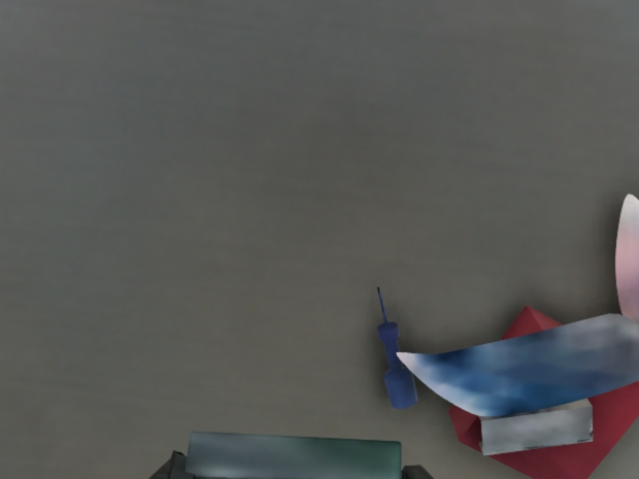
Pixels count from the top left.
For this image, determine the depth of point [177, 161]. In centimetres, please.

24.3 centimetres

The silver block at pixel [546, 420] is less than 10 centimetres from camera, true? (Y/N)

N

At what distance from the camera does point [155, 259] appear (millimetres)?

253 millimetres

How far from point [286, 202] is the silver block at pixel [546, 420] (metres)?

0.092 metres

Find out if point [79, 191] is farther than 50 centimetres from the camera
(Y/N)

N

